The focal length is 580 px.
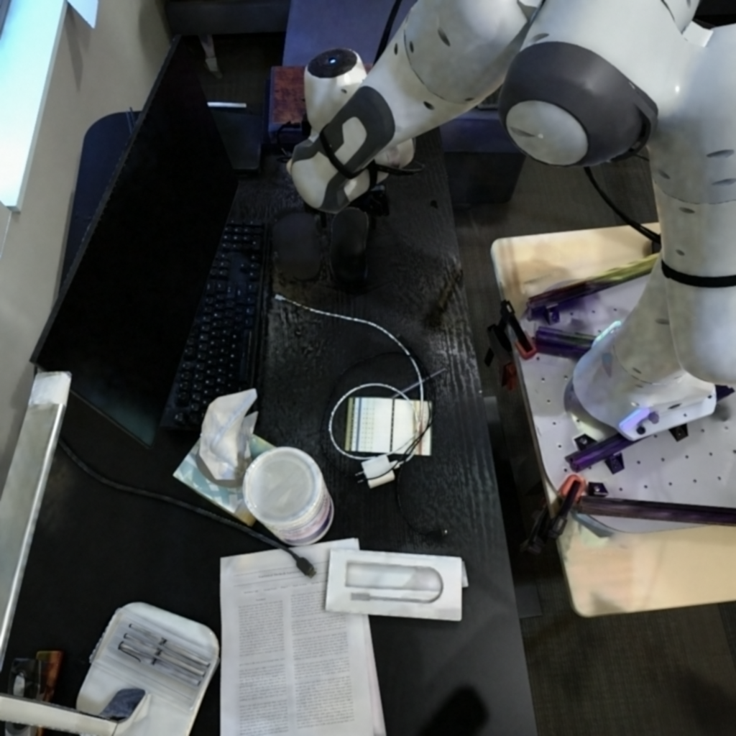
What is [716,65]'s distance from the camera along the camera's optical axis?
42.3 cm

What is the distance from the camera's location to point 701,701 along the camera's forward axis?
1.477 m

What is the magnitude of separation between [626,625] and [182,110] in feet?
5.211

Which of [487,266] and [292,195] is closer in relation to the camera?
[292,195]

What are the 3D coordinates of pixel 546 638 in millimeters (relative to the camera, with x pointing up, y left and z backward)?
(-712, -470, -1540)

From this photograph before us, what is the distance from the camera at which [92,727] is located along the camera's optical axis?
0.684m

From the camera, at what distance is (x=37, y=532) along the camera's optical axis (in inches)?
37.75

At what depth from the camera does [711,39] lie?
0.433 metres

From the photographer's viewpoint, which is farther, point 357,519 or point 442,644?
point 357,519

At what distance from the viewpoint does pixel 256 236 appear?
1.151m

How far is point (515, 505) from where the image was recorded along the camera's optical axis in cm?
158.2

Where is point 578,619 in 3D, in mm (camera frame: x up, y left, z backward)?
(-669, -560, -1557)

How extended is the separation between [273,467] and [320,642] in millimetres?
302

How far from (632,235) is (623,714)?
1181mm

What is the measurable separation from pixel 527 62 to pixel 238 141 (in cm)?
97.9

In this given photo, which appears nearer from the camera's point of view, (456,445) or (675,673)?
(456,445)

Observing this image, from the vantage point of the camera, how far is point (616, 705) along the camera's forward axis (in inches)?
58.11
